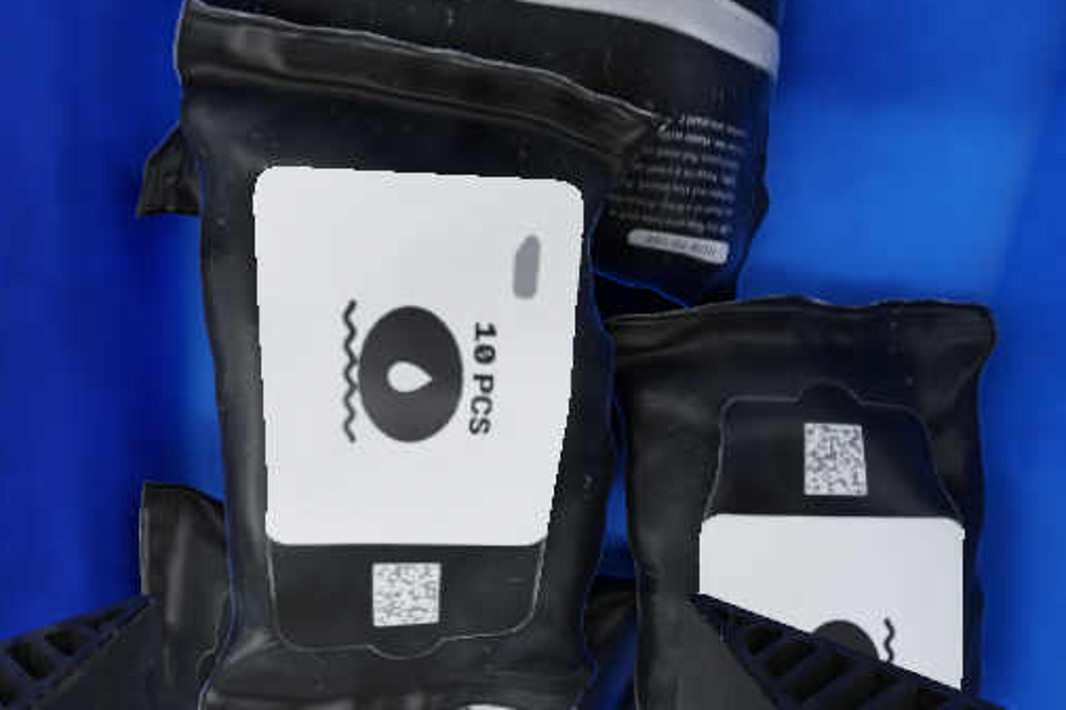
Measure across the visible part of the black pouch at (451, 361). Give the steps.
Physical size ≈ 7.2 cm
Edges: (213, 371), (614, 355)
Size in pixels = √((614 - 213)² + (371 - 355)²) = 401 px
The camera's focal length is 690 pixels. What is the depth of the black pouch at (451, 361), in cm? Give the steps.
Distance = focal length · physical size / size in pixels = 690 · 7.2 / 401 = 12.4 cm
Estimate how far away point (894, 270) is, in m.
0.159
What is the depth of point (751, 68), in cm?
13.2
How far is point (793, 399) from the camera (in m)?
0.142
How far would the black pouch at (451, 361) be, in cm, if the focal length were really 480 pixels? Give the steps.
Distance = focal length · physical size / size in pixels = 480 · 7.2 / 401 = 8.6 cm
